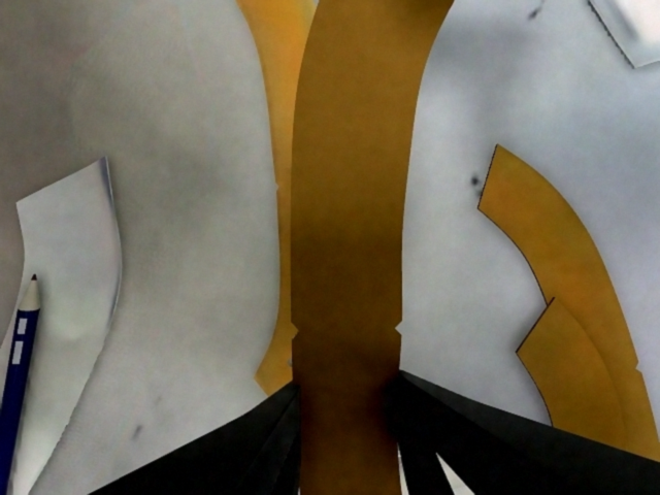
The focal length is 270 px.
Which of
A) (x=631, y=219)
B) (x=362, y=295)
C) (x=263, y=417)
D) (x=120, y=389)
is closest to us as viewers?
(x=263, y=417)

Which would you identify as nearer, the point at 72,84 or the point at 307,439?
the point at 307,439

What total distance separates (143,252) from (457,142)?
157mm

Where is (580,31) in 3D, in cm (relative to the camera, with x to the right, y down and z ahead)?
(10.3, -8.9, 11.3)

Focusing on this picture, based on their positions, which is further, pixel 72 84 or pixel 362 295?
pixel 72 84

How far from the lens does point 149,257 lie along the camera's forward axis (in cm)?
13.5

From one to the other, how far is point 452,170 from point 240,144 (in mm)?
97

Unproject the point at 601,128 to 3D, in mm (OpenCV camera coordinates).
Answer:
(115, -50, 115)

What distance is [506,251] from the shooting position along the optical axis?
0.399 ft

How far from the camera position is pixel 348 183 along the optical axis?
0.069 m

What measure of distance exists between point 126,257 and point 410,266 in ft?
0.457

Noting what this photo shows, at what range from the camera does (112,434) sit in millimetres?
144

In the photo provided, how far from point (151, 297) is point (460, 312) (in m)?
0.150

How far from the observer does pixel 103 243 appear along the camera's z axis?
0.441 feet

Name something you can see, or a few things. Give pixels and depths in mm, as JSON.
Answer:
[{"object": "blue pencil", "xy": [9, 424], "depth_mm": 139}, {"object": "curved white paper strip", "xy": [67, 353], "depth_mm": 141}, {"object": "tan template", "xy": [550, 224], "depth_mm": 118}]

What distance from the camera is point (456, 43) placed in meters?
0.117

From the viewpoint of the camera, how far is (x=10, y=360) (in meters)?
0.134

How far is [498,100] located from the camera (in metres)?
0.117
